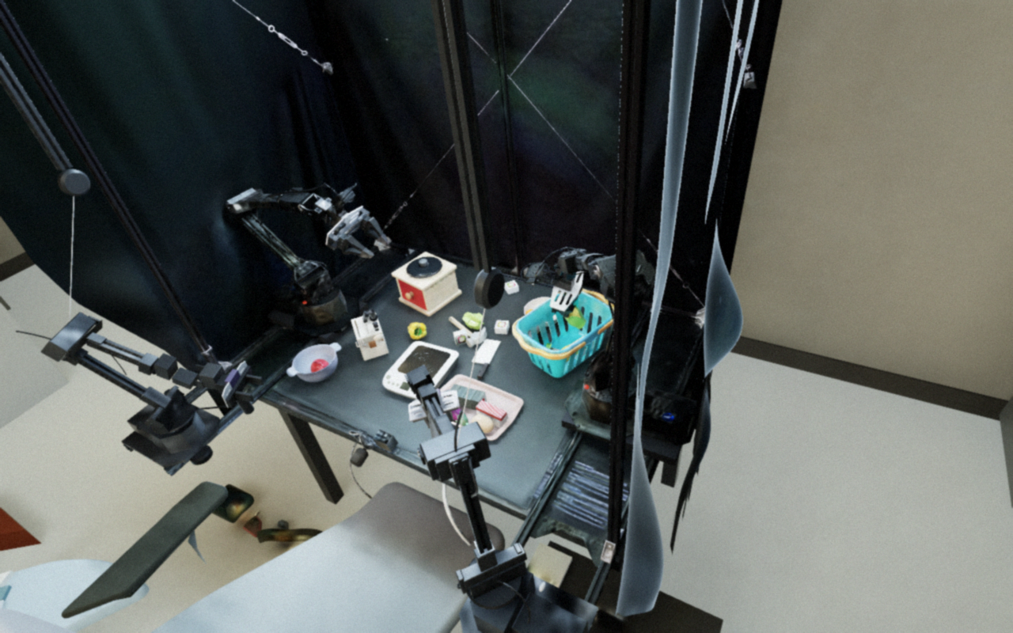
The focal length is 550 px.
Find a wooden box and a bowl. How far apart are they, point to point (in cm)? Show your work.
Wooden box: pixel (427, 294), depth ≈ 169.1 cm
Bowl: pixel (316, 350), depth ≈ 159.4 cm
Difference in the image plane ≈ 35.1 cm
Depth difference = 169.1 − 159.4 = 9.7 cm
Total distance = √(difference in the image plane² + depth difference²) = √(35.1² + 9.7²) = 36.4 cm
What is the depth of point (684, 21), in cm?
51.5
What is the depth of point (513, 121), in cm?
150.5
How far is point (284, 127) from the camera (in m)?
1.60
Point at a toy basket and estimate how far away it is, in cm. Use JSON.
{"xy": [527, 321], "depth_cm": 148.1}
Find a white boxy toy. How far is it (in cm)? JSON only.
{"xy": [374, 346], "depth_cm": 160.2}
